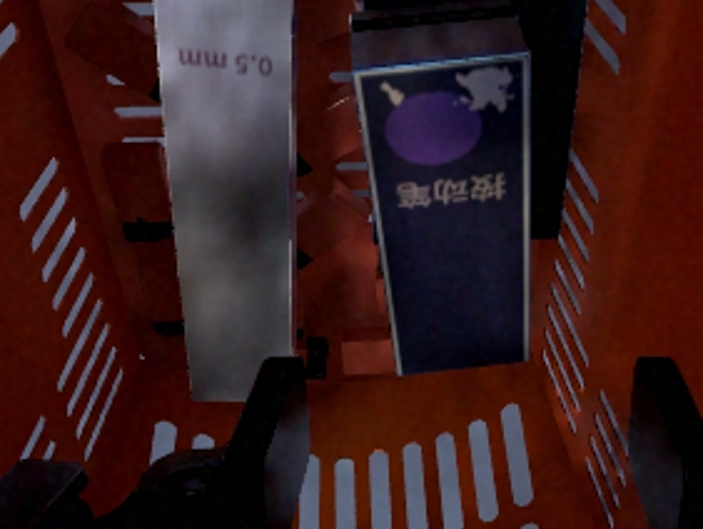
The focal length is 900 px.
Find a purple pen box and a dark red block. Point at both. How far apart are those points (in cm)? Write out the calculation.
Purple pen box: at (457, 218), depth: about 29.9 cm
Dark red block: at (120, 28), depth: about 32.0 cm
Difference across the image: about 13.7 cm
Depth difference = 32.0 - 29.9 = 2.1 cm
Straight-line distance = sqrt(difference across the image^2 + depth difference^2) = sqrt(13.7^2 + 2.1^2) = 13.9 cm
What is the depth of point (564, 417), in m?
0.410
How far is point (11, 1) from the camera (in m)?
0.302
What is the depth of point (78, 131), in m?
0.356
